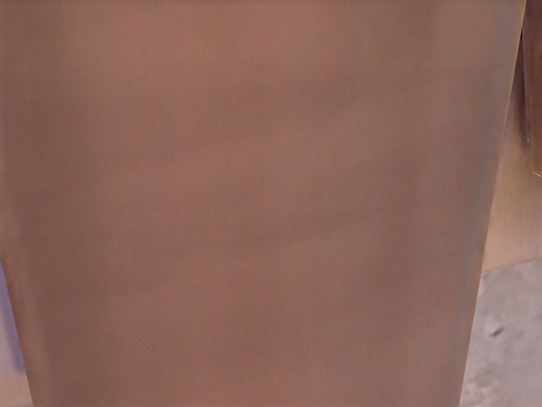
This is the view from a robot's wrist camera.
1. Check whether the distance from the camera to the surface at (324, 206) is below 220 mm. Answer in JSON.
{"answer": true}
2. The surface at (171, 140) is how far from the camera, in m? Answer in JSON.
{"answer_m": 0.074}
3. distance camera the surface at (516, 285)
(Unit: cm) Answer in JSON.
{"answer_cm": 115.0}
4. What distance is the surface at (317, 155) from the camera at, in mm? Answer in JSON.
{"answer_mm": 84}
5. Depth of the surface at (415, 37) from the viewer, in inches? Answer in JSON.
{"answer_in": 3.3}
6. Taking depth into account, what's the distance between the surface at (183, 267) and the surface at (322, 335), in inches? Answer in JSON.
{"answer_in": 1.1}
